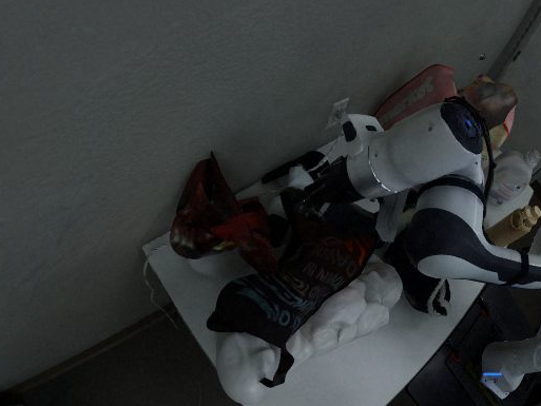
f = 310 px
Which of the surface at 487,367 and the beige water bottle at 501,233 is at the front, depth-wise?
the surface at 487,367
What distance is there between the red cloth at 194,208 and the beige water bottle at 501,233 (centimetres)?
97.9 centimeters
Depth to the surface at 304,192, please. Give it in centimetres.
72.8 centimeters
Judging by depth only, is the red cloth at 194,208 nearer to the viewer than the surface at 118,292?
yes
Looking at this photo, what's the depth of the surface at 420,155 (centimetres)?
31.9 centimeters
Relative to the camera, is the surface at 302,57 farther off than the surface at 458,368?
no
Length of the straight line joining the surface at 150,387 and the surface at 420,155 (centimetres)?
168.1 centimeters
